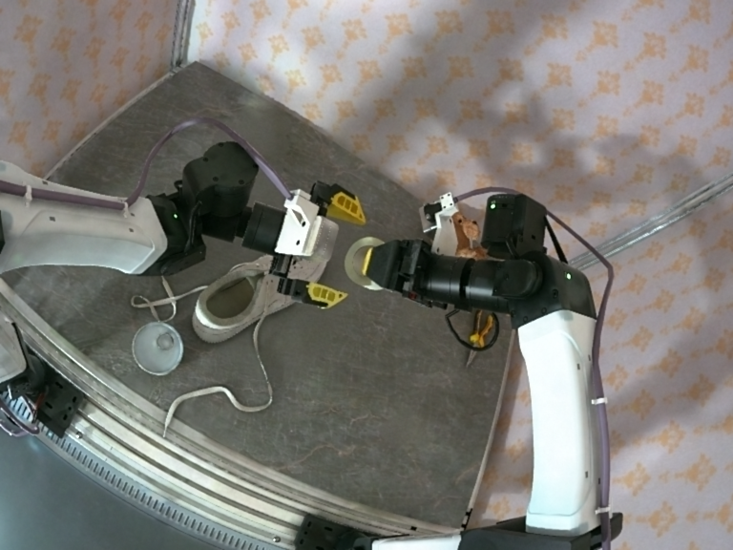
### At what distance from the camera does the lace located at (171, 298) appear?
516 millimetres

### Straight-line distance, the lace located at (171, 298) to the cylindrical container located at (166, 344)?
117 millimetres

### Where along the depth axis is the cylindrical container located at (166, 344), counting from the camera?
426 millimetres

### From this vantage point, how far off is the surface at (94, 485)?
348 millimetres

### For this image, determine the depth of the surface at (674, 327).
481 millimetres

